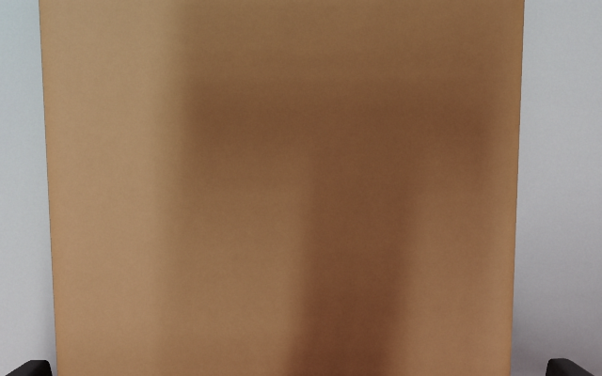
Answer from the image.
Report the depth value at the spot at pixel (520, 179). (in cm) 15.9 cm.
Report the depth value at the spot at pixel (153, 182). (in cm) 9.4 cm.
Report the depth value at the spot at pixel (4, 63). (in cm) 15.6 cm.
Report the depth value at the spot at pixel (229, 168). (in cm) 9.4 cm.
Report the depth value at the spot at pixel (576, 87). (in cm) 15.7 cm.
